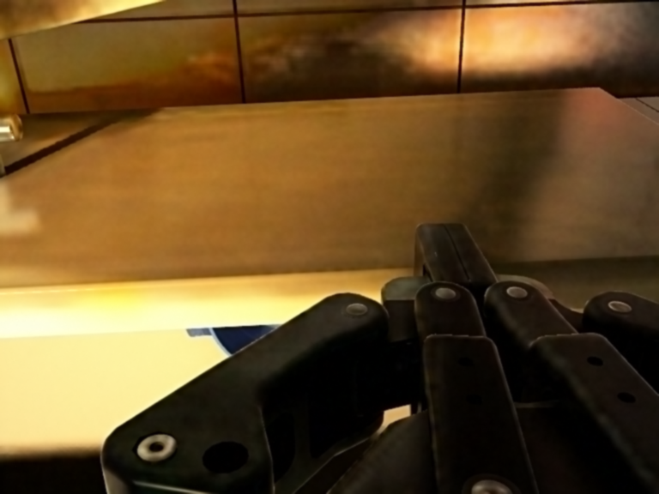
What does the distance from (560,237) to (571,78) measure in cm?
94.5

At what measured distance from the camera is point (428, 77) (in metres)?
1.056

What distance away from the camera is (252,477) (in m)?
0.084

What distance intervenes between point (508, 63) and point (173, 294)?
0.964 m

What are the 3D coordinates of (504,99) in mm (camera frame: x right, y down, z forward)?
(101, -86, 372)

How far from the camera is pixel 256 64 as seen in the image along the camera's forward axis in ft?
3.404

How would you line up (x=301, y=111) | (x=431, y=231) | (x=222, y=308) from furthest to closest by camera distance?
(x=301, y=111) → (x=222, y=308) → (x=431, y=231)

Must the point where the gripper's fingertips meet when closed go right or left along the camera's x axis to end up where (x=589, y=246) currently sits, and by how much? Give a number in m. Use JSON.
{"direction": "right", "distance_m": 0.057}

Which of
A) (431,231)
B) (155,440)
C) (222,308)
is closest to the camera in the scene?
(155,440)

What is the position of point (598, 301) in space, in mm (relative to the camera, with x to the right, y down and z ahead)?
(53, 11, 126)

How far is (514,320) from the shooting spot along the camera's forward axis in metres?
0.119

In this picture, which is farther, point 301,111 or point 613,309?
point 301,111

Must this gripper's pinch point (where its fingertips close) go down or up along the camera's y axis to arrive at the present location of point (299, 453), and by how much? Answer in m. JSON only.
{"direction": "down", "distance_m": 0.033}

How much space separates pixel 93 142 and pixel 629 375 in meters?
0.294

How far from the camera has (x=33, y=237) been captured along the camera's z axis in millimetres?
234

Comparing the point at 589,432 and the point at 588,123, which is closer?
the point at 589,432

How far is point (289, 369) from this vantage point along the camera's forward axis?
105mm

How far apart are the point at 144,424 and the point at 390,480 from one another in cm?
3.6

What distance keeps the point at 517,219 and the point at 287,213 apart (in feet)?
0.278

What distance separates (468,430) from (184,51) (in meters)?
1.028

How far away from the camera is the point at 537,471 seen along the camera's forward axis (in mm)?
88

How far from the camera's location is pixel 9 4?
0.867ft

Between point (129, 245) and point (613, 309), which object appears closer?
point (613, 309)

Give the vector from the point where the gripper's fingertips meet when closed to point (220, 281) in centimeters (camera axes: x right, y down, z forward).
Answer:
(-6.3, 0.8, 2.9)

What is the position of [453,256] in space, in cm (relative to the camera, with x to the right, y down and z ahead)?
(2.9, 0.2, 14.9)

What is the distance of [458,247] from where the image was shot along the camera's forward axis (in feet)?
0.507

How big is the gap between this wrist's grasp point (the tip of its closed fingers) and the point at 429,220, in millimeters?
61
